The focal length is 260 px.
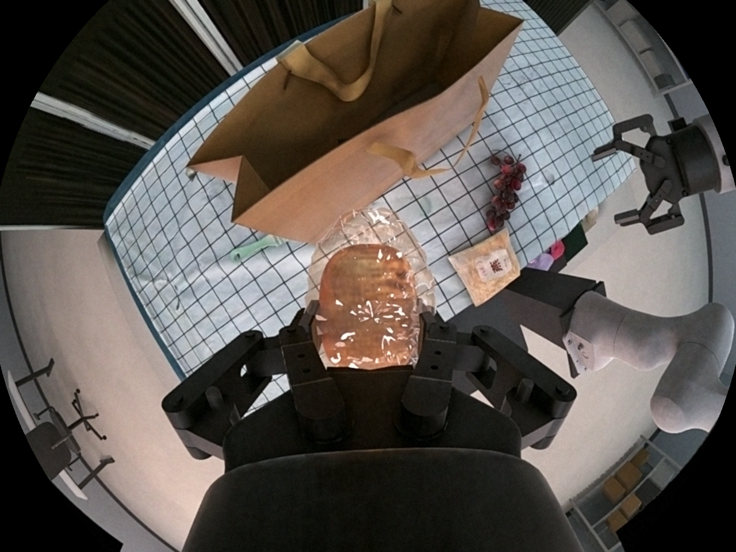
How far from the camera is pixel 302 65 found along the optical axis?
19.5 cm

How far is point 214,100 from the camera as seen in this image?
1.368 ft

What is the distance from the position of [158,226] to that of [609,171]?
1.138 m

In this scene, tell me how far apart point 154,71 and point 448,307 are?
3.237 ft

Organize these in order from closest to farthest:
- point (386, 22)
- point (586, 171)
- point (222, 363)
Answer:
point (222, 363)
point (386, 22)
point (586, 171)

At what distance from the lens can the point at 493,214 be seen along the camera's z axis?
1.449ft

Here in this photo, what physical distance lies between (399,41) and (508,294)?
771 mm

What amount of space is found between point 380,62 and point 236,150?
9.01 inches

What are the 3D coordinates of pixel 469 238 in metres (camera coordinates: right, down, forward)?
(0.192, -0.070, 0.466)

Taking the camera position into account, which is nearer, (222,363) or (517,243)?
(222,363)

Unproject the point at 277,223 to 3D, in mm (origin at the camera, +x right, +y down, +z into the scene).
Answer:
(-97, -57, 265)

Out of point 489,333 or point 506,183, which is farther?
point 506,183

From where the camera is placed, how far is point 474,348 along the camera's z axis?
0.105 m

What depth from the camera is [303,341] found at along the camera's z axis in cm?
10.3

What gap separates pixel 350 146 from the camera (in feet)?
0.672

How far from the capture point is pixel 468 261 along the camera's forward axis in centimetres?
44.6

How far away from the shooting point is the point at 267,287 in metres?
0.476
